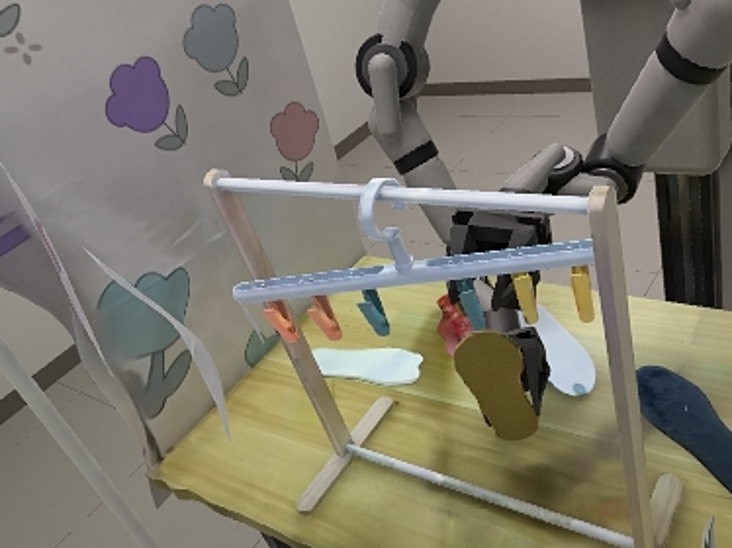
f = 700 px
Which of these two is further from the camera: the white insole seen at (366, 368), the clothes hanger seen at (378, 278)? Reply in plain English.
The white insole.
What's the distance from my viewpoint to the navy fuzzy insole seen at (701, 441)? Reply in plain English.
0.816 m.
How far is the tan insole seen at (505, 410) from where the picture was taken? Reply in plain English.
It's 0.819 m away.
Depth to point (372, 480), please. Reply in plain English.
0.937 m, roughly.
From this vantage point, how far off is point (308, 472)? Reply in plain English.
0.986 m from the camera.
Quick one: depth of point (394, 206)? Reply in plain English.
Roughly 0.651 m from the viewpoint.
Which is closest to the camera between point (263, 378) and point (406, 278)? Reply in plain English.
Point (406, 278), it seems.
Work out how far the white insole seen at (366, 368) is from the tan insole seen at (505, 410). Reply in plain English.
~0.352 m
